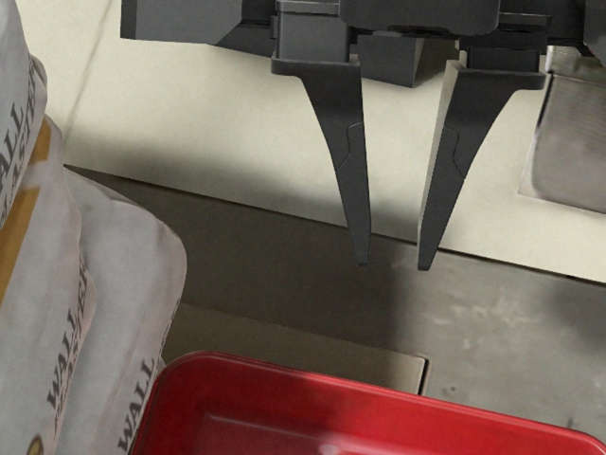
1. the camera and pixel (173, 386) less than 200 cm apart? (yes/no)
Yes.
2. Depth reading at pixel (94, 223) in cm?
~92.7 cm.
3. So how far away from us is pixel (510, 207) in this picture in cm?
~129.0 cm.
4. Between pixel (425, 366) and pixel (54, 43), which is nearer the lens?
Pixel (425, 366).
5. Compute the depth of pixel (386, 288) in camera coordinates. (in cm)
~118.5 cm.
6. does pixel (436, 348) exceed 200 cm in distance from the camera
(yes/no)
No.
